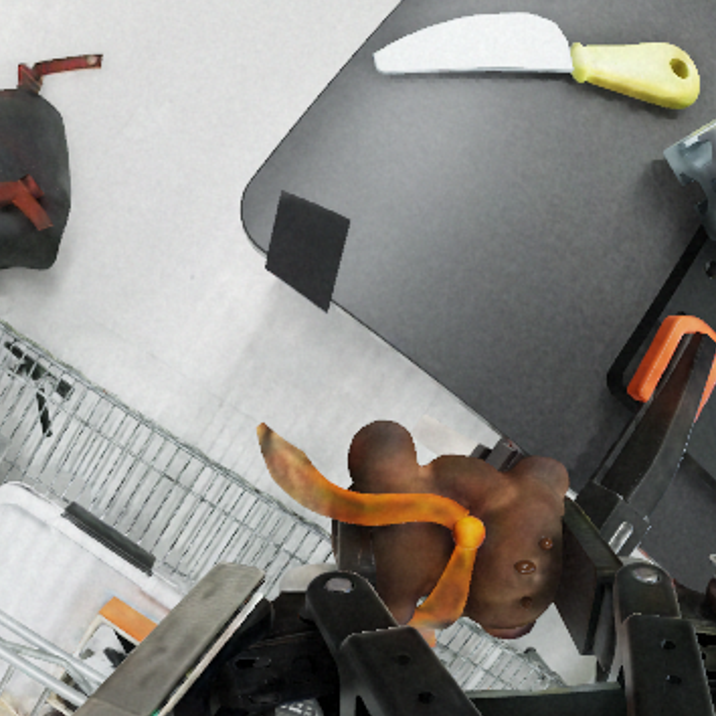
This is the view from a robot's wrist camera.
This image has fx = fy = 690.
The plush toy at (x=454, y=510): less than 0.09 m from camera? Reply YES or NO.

NO

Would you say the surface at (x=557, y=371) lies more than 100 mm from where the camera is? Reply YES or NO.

YES

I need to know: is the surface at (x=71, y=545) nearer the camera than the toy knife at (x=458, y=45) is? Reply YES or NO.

NO

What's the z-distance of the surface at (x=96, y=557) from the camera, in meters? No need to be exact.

about 0.66 m

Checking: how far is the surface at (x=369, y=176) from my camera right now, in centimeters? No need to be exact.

about 23 cm

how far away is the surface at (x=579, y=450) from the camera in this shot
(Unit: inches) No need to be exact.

about 10 in

